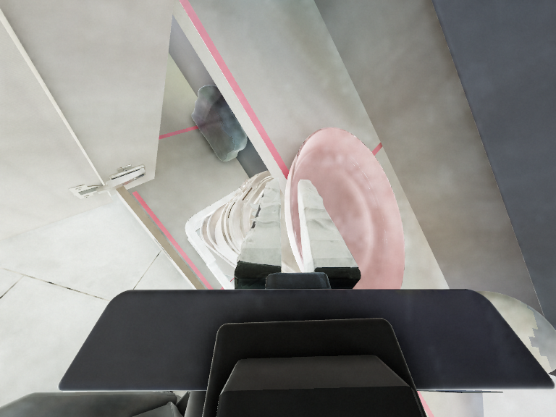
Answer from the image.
Query: Which is the more faraway one, the white basket seen at (x=226, y=280) or point (x=60, y=168)?
Result: The white basket seen at (x=226, y=280).
Query: Depth to point (x=253, y=269), please.
Result: 2.6 inches.
Query: Check if point (x=465, y=248) is closer to camera than point (x=224, y=131).
Result: Yes.
